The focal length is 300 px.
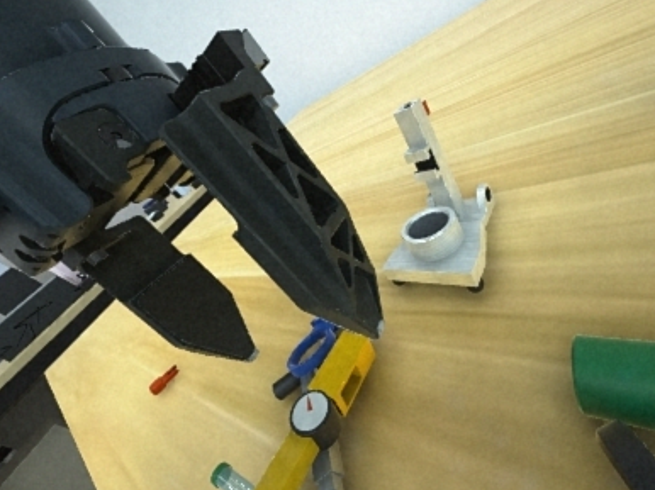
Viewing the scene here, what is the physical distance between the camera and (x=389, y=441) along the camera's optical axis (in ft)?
0.543

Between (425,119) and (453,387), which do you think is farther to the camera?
(425,119)

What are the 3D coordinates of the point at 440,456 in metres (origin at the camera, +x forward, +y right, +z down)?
(0.145, 0.056, 0.100)

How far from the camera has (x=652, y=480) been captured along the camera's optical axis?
0.069 m

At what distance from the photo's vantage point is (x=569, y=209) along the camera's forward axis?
18.2 cm

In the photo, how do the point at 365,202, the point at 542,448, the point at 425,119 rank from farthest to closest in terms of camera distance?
the point at 365,202
the point at 425,119
the point at 542,448

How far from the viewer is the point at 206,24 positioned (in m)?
1.238

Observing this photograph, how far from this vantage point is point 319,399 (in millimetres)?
176

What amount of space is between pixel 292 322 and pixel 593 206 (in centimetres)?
25.1

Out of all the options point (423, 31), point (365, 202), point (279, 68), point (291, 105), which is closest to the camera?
point (365, 202)

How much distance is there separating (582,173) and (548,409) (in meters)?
0.163

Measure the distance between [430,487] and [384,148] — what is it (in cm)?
40.6

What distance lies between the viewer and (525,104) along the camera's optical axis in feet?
0.963

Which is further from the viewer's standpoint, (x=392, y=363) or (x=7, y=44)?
(x=392, y=363)

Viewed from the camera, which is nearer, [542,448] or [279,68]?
[542,448]

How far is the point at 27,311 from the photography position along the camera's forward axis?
975 millimetres

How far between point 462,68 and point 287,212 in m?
0.571

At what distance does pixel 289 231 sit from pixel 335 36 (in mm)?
1202

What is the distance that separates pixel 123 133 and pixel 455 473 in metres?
0.177

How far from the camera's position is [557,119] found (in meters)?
0.246

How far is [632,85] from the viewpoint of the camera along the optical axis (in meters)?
0.215

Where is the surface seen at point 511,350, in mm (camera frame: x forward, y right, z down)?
(153, 99, 55)

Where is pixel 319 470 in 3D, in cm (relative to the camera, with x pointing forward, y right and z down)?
(16.7, -0.1, 11.6)
